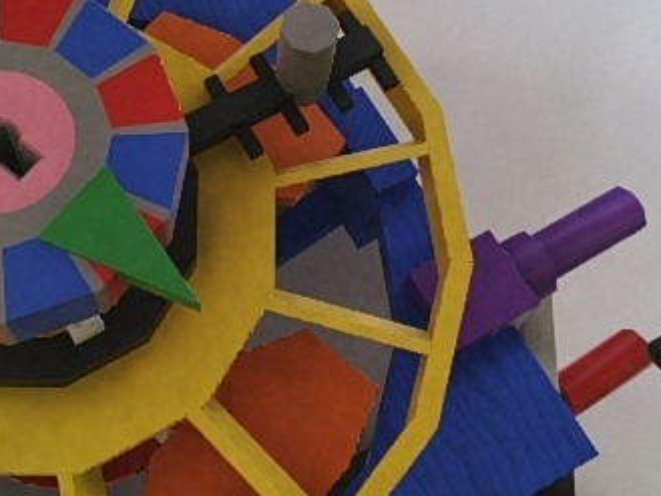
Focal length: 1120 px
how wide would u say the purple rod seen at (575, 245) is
1.6 cm
